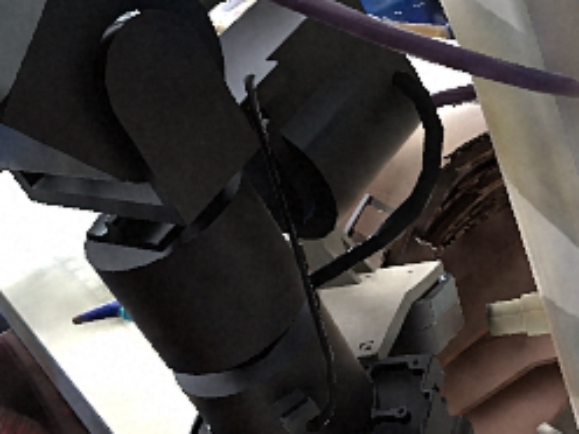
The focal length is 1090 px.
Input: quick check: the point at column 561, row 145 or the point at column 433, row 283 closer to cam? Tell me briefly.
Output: The point at column 561, row 145 is nearer the lens.
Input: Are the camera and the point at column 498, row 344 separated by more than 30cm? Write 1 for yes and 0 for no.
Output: 1
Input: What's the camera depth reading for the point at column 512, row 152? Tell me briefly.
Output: Estimated at 39.2cm.
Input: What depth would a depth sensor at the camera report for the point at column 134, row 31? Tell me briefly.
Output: About 28.2cm.
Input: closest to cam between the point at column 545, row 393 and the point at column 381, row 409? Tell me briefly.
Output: The point at column 381, row 409 is the nearer one.
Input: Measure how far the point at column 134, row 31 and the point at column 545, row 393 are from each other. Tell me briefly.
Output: The distance is about 29.2cm.
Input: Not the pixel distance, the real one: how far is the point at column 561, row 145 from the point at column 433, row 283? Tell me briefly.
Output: About 9.4cm apart.
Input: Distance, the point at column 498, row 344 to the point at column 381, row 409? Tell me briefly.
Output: roughly 14.8cm
